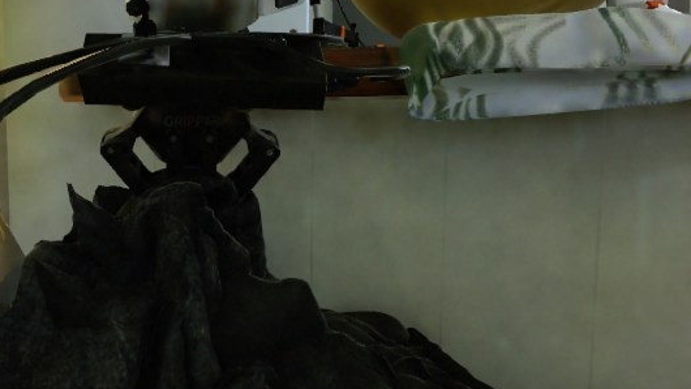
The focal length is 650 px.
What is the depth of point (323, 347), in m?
0.430
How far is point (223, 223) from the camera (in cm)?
46.8
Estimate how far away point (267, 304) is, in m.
0.417
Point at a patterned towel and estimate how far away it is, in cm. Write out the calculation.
Location: (496, 69)
Edge pixels: (543, 14), (551, 113)
Size in pixels = √((551 - 543)² + (113 - 14)²) = 99 px
True size ≈ 7.1 cm
Distance = focal length · true size / size in pixels = 650 · 7.1 / 99 = 46.6 cm
